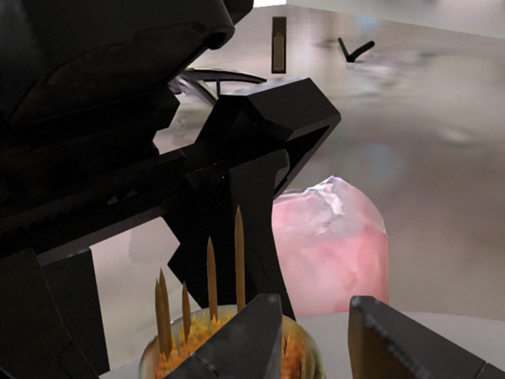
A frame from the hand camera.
my fingertips and pixel (x=25, y=179), less than 120mm apart? (yes/no)
=> Yes.
my fingertips and pixel (x=287, y=219), less than 800mm apart? (yes/no)
=> Yes.
my fingertips and pixel (x=112, y=47), less than 30mm apart? (yes/no)
=> No.
